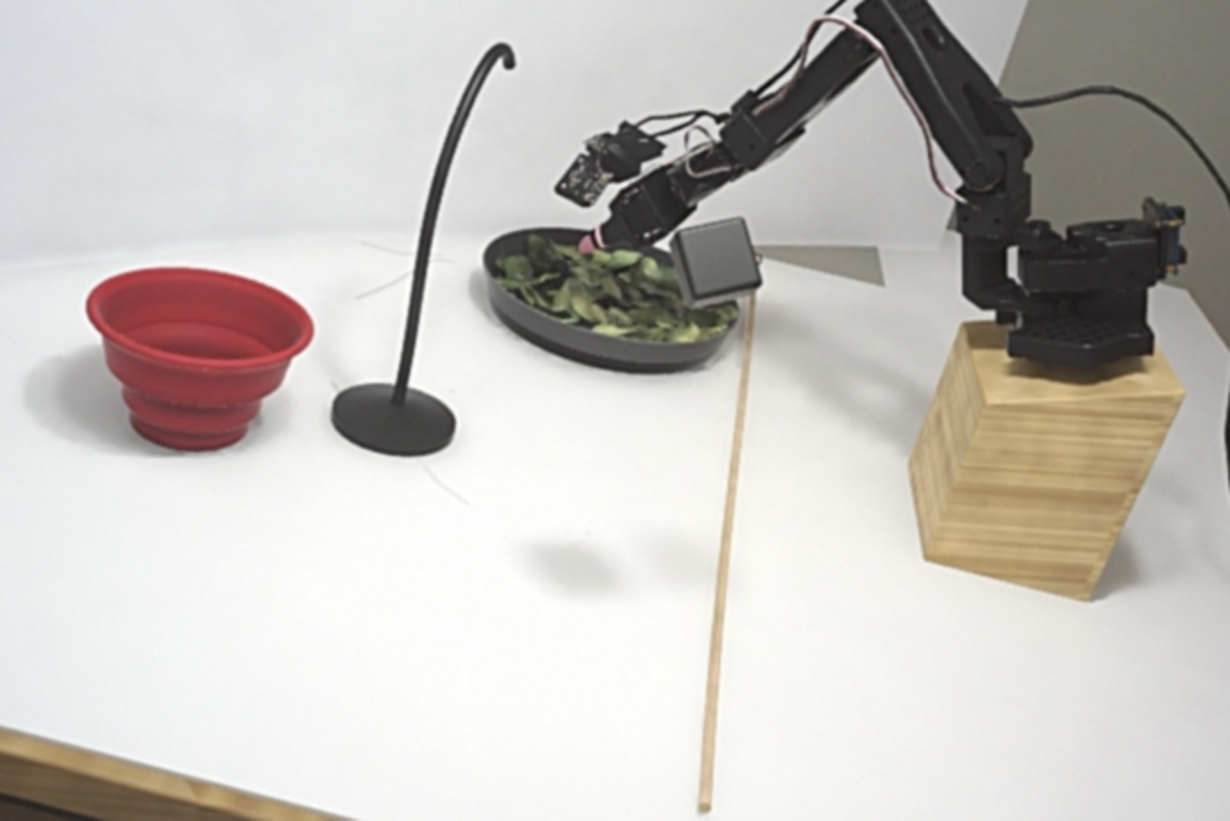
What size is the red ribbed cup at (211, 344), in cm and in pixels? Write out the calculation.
True span ≈ 12.6 cm
Edges: (119, 382), (305, 307)
Span in pixels = √((305 − 119)² + (382 − 307)²) = 201 px
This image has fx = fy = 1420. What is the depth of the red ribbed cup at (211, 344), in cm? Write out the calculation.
Depth = focal length × true span ÷ span in pixels = 1420 × 12.6 ÷ 201 = 89.0 cm
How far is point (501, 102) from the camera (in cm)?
122.0
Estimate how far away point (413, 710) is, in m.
0.710
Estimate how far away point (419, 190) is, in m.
1.228
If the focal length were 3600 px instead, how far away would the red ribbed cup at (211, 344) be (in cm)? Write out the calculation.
Depth = focal length × true span ÷ span in pixels = 3600 × 12.6 ÷ 201 = 225.7 cm
